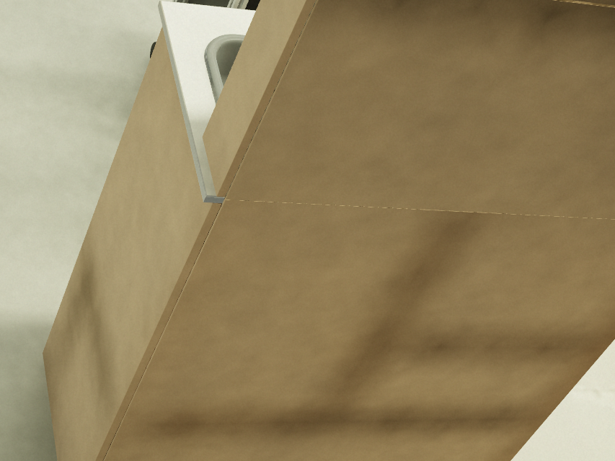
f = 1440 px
<question>Estimate the distance between the camera and the surface at (x=210, y=364). Use a full sentence.</question>
<answer>The estimated depth of the surface at (x=210, y=364) from the camera is 1.66 meters.</answer>
<question>Which one is closer up, the surface at (x=581, y=23) or the surface at (x=101, y=207)? Use a full sentence.</question>
<answer>Of the surface at (x=581, y=23) and the surface at (x=101, y=207), the one in front from the camera's view is the surface at (x=581, y=23).</answer>
<question>The surface at (x=213, y=115) closer than 3 meters to the lens? Reply YES or NO.</question>
<answer>YES</answer>
<question>Looking at this photo, what's the depth of the surface at (x=139, y=128)? Use a full sentence.</question>
<answer>Relative to the camera, the surface at (x=139, y=128) sits at a depth of 1.67 meters.</answer>
